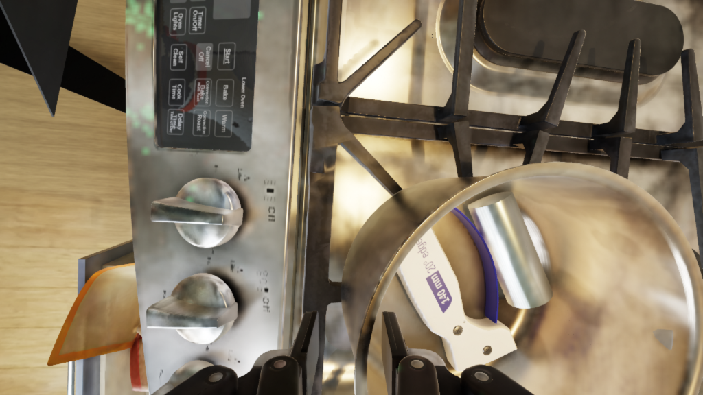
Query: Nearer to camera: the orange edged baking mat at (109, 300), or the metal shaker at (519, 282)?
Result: the metal shaker
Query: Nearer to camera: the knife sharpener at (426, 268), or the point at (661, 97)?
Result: the knife sharpener at (426, 268)
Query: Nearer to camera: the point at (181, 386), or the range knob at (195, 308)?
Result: the point at (181, 386)
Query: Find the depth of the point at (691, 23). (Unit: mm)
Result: 350 mm
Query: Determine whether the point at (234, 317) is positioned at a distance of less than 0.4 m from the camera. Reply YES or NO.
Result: YES
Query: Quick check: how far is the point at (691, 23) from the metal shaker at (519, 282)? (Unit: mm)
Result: 399 mm
